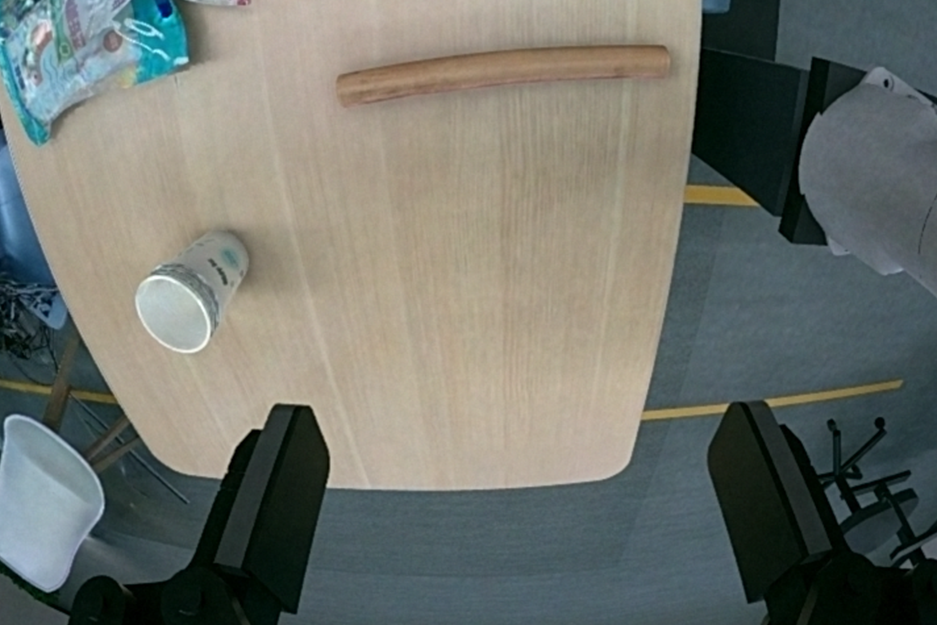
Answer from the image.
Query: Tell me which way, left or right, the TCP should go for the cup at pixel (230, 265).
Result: Left.
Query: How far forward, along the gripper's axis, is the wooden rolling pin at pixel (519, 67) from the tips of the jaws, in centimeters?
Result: 27.3 centimeters.
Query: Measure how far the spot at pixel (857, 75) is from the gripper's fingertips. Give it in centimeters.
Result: 41.7 centimeters.
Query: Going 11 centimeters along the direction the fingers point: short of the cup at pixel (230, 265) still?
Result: Yes.
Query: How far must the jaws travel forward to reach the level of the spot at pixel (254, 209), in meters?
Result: 0.289 meters.
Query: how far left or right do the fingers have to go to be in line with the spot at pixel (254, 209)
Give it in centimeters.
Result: Left: 21.7 centimeters.
